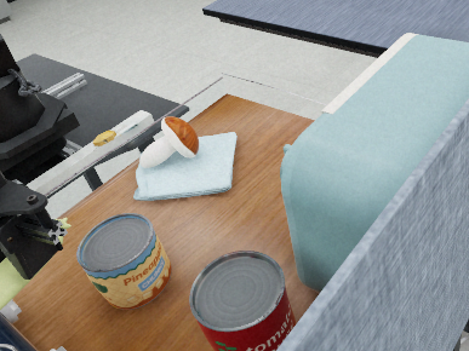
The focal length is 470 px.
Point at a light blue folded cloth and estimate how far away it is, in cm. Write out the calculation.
Position in the image: (167, 178)
Opposite edges: (135, 175), (232, 161)
Span in pixels = √((232 − 135)² + (175 − 161)²) = 98 px
Real span ≈ 11.9 cm
Depth = focal length × real span ÷ span in pixels = 470 × 11.9 ÷ 98 = 57.1 cm
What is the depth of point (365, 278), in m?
0.215
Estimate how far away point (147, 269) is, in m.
0.416
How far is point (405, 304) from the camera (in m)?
0.280
